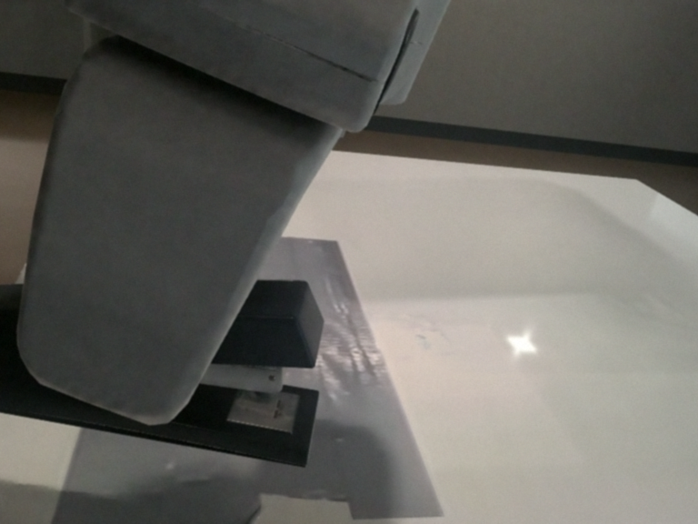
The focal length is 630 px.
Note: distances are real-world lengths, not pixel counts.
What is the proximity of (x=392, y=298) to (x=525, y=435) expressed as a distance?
0.165 m

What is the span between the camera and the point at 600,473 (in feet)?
1.200

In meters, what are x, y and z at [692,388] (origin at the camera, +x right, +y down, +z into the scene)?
(0.249, 0.092, 0.463)

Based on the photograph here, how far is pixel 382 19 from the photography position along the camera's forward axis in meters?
0.119

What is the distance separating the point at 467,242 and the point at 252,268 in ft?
1.778

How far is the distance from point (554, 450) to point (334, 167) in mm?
500

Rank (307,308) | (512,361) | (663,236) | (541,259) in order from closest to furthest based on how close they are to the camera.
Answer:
(307,308), (512,361), (541,259), (663,236)

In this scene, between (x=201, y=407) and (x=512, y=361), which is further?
(x=512, y=361)

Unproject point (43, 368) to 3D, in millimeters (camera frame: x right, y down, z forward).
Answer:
(-63, 22, 129)

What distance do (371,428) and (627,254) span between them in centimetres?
44.2

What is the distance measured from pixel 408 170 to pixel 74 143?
2.426 feet

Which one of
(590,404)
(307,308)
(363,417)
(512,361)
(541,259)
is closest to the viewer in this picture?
(307,308)

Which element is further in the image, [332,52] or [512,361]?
[512,361]

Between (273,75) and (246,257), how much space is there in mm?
34

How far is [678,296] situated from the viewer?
1.996 feet

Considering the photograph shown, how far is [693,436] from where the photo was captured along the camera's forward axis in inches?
16.24

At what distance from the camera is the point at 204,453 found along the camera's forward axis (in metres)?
0.328

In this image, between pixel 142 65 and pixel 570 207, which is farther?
pixel 570 207

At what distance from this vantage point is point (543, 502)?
33.8 cm

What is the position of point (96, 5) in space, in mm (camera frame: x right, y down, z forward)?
(-46, -47, 114)

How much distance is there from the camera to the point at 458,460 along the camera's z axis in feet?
1.166

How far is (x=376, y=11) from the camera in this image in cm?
12.0

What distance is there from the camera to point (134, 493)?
0.298 metres
